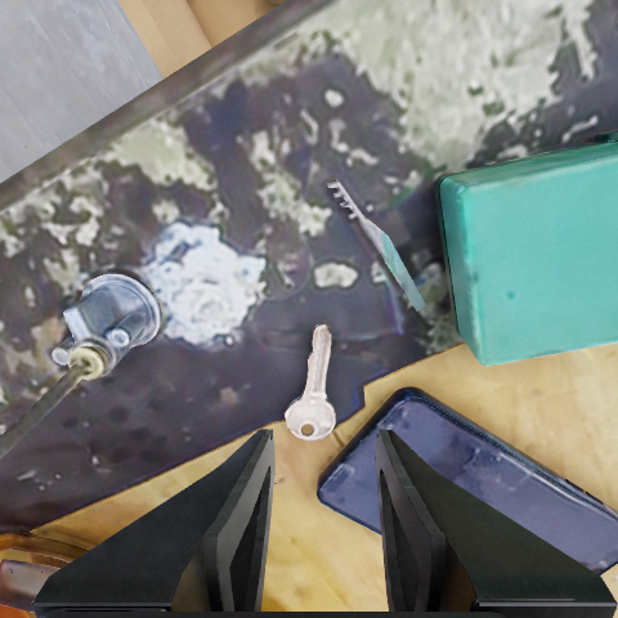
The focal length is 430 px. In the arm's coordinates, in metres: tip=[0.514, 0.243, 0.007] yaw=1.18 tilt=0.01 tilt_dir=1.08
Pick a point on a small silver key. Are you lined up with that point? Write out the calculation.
Small silver key: pixel (323, 421)
Spot straight below the gripper: (325, 363)
Gap right in the picture: about -0.001 m
Gap up in the picture: about -0.031 m
Picture right, in the arm's axes = (cos(yaw), sin(yaw)) = (cos(1.18), sin(1.18)) = (0.381, 0.925)
Picture up, in the arm's axes = (-sin(yaw), cos(yaw)) = (-0.925, 0.381)
Move = gap right * picture right + gap up * picture up = -0.001 * (0.381, 0.925) + (-0.031) * (-0.925, 0.381) = (0.028, -0.013) m
Goal = tip + move = (0.514, 0.243) + (0.028, -0.013) = (0.542, 0.230) m
Length of the move = sqrt(0.028^2 + (-0.013)^2) = 0.031 m
Lined up (within 0.02 m)? 0.031 >= 0.02, so no
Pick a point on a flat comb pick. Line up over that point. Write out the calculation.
Flat comb pick: pixel (407, 282)
Spot straight below the gripper: (325, 363)
Gap right in the picture: about 0.034 m
Gap up in the picture: about 0.038 m
Picture right, in the arm's axes = (cos(yaw), sin(yaw)) = (cos(1.18), sin(1.18)) = (0.381, 0.925)
Picture up, in the arm's axes = (-sin(yaw), cos(yaw)) = (-0.925, 0.381)
Move = gap right * picture right + gap up * picture up = 0.034 * (0.381, 0.925) + 0.038 * (-0.925, 0.381) = (-0.022, 0.046) m
Goal = tip + move = (0.514, 0.243) + (-0.022, 0.046) = (0.492, 0.289) m
Length of the move = sqrt((-0.022)^2 + 0.046^2) = 0.051 m
Lined up to begin with (within 0.02 m)? 0.051 >= 0.02, so no
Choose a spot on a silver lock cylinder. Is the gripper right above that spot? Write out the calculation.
Silver lock cylinder: pixel (98, 340)
Spot straight below the gripper: (325, 363)
Gap right in the picture: about -0.086 m
Gap up in the picture: about 0.023 m
Picture right, in the arm's axes = (cos(yaw), sin(yaw)) = (cos(1.18), sin(1.18)) = (0.381, 0.925)
Picture up, in the arm's axes = (-sin(yaw), cos(yaw)) = (-0.925, 0.381)
Move = gap right * picture right + gap up * picture up = -0.086 * (0.381, 0.925) + 0.023 * (-0.925, 0.381) = (-0.054, -0.071) m
Goal = tip + move = (0.514, 0.243) + (-0.054, -0.071) = (0.460, 0.172) m
Length of the move = sqrt((-0.054)^2 + (-0.071)^2) = 0.089 m
Lined up (within 0.02 m)? 0.089 >= 0.02, so no
